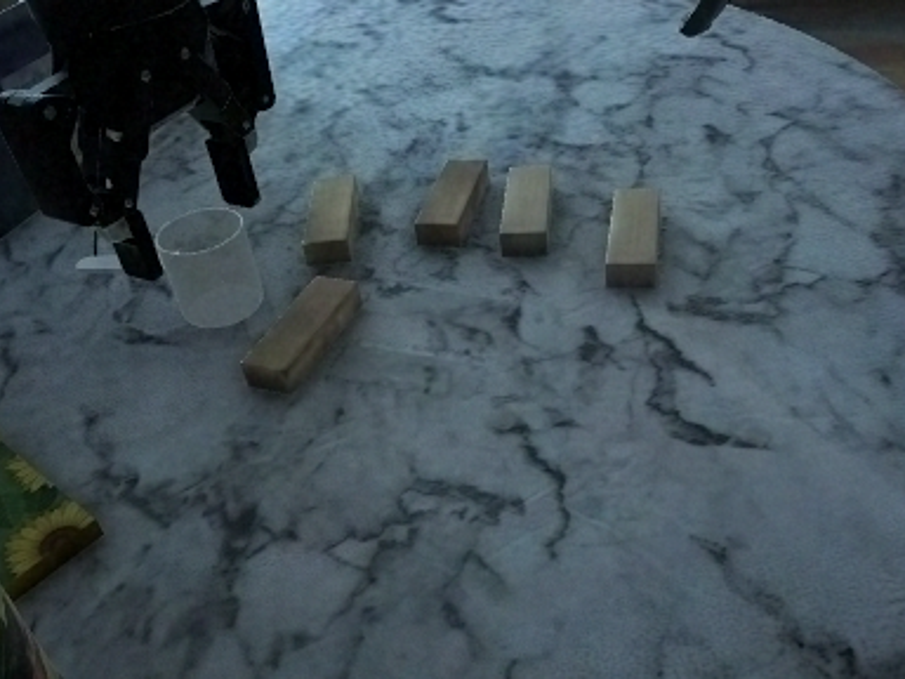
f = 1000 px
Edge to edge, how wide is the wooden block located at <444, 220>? I'd estimate 29 millimetres.
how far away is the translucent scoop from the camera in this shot It's 508 millimetres away.
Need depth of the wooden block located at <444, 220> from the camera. The camera is 554 millimetres from the wooden block located at <444, 220>.
